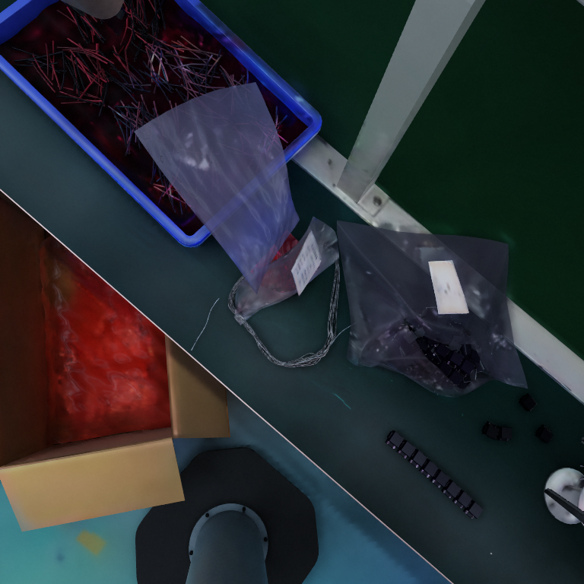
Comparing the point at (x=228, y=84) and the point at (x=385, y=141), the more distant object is the point at (x=228, y=84).
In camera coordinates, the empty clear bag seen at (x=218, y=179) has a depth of 20.0 in.
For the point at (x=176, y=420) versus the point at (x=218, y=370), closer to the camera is the point at (x=218, y=370).
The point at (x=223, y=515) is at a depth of 45.3 in.
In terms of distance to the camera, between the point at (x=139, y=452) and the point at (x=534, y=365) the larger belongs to the point at (x=139, y=452).
